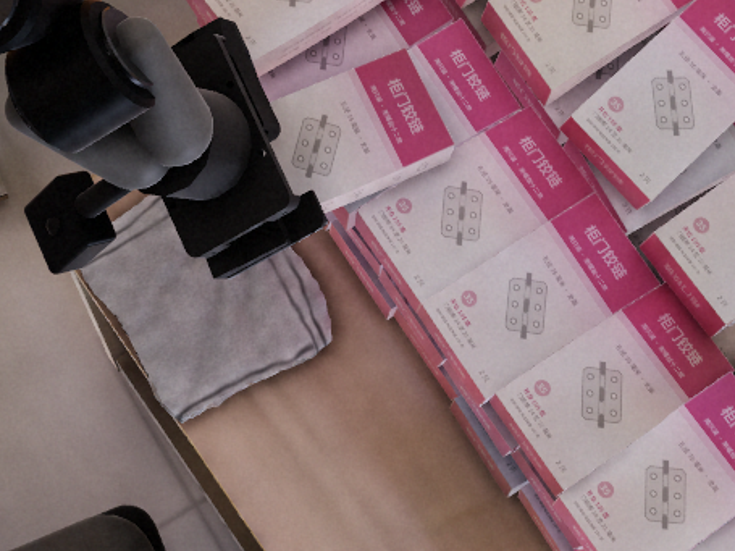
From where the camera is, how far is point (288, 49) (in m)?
1.009

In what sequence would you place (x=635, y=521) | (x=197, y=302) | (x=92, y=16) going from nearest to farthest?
1. (x=92, y=16)
2. (x=635, y=521)
3. (x=197, y=302)

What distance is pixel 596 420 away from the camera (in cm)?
99.5

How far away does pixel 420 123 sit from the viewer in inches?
39.28

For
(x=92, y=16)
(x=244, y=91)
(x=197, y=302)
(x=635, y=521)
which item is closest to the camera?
(x=92, y=16)

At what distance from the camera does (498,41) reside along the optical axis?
3.414ft

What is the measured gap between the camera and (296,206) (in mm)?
898

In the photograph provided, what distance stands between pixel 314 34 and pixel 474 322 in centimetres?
19.0

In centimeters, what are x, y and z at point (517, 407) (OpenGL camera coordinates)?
(8.5, -7.5, -99.3)

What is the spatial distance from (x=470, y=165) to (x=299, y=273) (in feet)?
0.432

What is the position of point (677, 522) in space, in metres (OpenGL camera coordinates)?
(0.173, -0.138, -0.985)

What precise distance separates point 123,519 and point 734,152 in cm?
59.4

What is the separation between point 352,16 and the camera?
40.45 inches

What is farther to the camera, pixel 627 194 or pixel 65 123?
pixel 627 194

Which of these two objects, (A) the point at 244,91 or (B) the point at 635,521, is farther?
(B) the point at 635,521

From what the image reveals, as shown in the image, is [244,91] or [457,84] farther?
[457,84]

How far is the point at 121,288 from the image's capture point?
1072 millimetres

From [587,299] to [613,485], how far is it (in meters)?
0.107

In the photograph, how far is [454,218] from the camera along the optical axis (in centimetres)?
101.8

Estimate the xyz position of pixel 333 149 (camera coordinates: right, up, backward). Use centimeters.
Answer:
(-1.9, 7.1, -99.0)

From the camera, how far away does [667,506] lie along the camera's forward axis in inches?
38.85

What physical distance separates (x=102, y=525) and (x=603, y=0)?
1.964 ft

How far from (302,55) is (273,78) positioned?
22 mm
